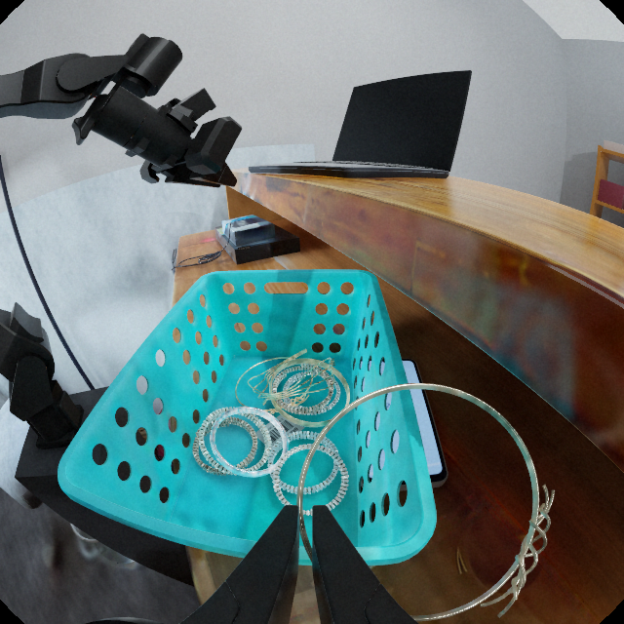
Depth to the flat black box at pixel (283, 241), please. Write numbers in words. seventy-one centimetres
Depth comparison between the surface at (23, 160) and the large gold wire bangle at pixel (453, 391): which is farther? the surface at (23, 160)
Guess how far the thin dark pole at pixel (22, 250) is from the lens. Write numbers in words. sixty-six centimetres
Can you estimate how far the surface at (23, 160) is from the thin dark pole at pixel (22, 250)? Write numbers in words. thirty-nine centimetres
